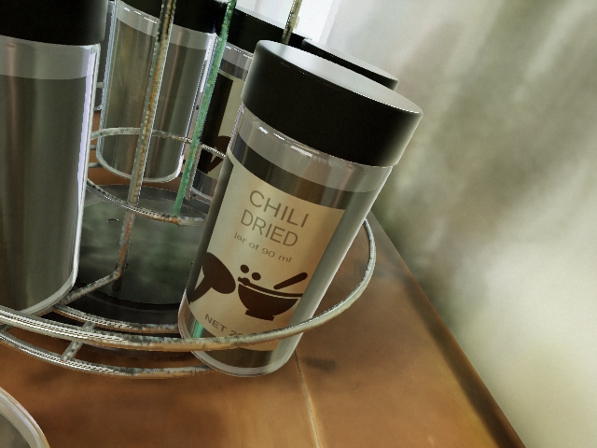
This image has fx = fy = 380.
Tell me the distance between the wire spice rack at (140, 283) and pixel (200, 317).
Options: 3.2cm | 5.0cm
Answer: 5.0cm
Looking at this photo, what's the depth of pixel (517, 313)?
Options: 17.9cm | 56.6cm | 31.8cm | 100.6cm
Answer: 17.9cm
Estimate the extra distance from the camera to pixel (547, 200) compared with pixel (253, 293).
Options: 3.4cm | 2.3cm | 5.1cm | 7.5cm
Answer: 7.5cm
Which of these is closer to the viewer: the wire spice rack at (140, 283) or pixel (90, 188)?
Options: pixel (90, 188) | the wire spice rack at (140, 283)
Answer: pixel (90, 188)
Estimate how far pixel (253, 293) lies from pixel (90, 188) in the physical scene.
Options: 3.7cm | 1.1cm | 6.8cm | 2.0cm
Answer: 6.8cm
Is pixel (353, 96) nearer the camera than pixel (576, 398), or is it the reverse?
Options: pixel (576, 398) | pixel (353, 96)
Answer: pixel (353, 96)
